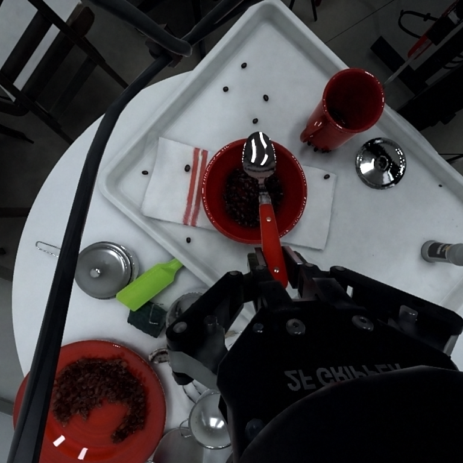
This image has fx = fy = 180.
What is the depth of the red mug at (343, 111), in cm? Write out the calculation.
Actual size ≈ 8.4 cm
Opposite edges: (320, 99), (371, 126)
Apparent size = √((371 − 320)² + (126 − 99)²) = 58 px
Depth = focal length × actual size / apparent size = 180 × 8.4 / 58 = 26.1 cm
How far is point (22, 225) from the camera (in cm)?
103.3
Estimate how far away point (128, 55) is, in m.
1.039
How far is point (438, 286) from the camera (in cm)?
35.3
